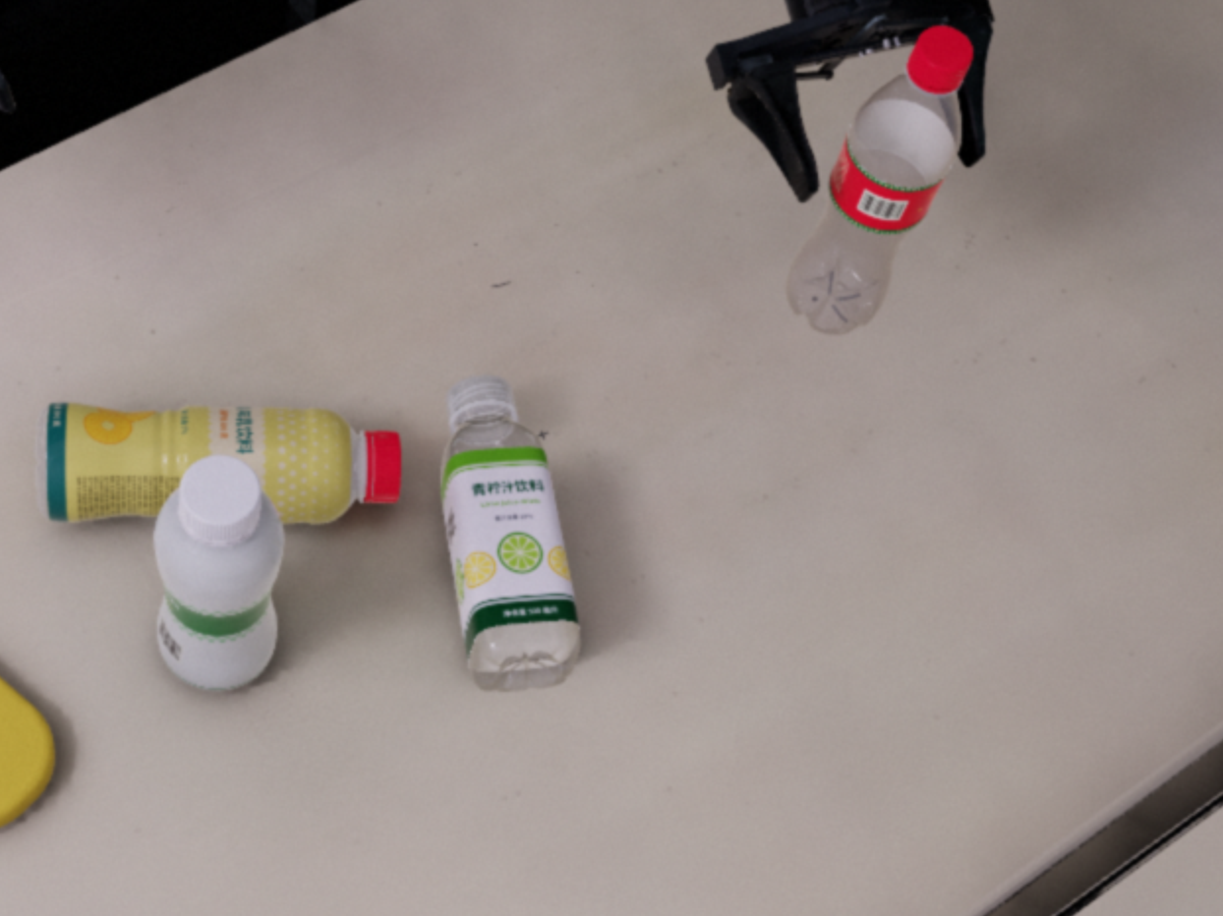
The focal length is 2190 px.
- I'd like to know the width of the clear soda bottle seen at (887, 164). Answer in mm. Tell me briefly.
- Probably around 55 mm.
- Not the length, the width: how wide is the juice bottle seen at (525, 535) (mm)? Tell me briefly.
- Maybe 63 mm.
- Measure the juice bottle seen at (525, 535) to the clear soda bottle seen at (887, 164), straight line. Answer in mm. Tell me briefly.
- Best guess: 277 mm.
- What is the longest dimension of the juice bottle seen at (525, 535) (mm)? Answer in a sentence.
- I make the juice bottle seen at (525, 535) about 166 mm.
